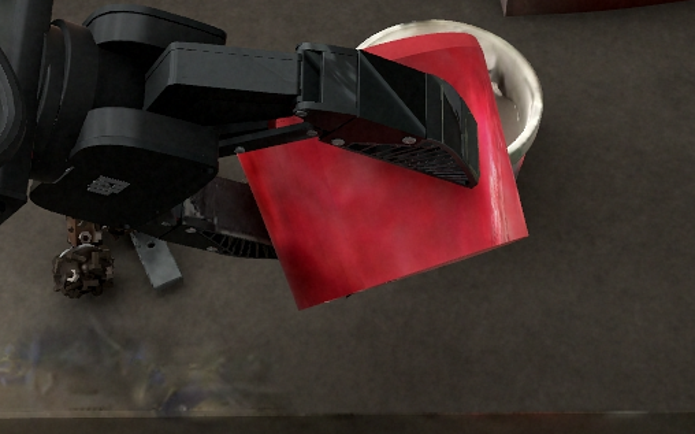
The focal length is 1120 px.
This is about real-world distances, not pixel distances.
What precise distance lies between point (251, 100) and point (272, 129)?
0.02m

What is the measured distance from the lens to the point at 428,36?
426 mm

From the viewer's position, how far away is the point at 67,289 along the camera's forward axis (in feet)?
1.91

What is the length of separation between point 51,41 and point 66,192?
5.7cm

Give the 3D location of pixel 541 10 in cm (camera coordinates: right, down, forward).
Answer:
(12.0, -12.8, 70.0)

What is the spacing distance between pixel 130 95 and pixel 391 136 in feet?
0.29

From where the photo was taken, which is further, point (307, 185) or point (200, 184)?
point (307, 185)

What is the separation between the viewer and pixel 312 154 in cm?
42.1

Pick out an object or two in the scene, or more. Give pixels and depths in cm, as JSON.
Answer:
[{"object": "grey bracket", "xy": [167, 270], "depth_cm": 59.8}]

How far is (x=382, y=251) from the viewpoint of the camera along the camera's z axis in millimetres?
417

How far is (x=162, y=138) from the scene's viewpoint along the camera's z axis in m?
0.37

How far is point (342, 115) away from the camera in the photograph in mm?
369

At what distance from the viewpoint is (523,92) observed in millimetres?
599

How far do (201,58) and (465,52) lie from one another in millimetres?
119

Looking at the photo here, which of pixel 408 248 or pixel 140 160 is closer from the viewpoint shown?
pixel 140 160

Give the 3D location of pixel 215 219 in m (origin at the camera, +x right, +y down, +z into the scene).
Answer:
(-0.056, 0.001, 0.474)

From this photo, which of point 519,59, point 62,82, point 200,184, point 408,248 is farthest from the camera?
point 519,59

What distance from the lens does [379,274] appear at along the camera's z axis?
0.42m
